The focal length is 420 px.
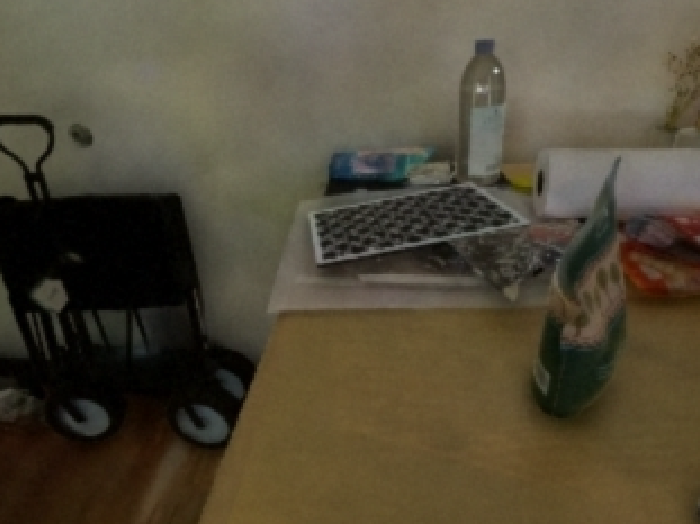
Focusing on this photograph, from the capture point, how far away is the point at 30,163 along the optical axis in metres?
1.04

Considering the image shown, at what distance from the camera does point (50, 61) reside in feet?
2.94

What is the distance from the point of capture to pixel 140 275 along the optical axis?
1.01 metres

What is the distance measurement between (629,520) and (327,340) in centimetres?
28.3

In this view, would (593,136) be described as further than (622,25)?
Yes

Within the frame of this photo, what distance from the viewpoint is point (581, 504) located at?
33.0cm

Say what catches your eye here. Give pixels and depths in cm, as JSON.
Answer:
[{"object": "snack packet", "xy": [638, 226], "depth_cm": 57.3}, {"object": "black folding wagon", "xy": [50, 270], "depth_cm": 99.7}, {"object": "white sheet", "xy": [300, 270], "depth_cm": 60.5}, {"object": "green snack bag", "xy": [590, 318], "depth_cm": 32.9}]

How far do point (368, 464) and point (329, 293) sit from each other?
23.4cm

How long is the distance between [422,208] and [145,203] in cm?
62.8

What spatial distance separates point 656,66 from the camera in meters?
0.82

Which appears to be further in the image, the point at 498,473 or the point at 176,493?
the point at 176,493

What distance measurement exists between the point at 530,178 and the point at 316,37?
52.3cm

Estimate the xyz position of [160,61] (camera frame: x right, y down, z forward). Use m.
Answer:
(-0.442, -0.467, 0.877)

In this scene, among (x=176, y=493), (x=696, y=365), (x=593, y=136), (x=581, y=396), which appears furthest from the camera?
(x=176, y=493)

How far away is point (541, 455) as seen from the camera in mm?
362

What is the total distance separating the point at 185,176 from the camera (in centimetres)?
102.7

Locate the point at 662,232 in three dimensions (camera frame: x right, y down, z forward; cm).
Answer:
(38.3, -4.5, 55.3)

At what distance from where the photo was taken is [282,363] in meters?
0.46
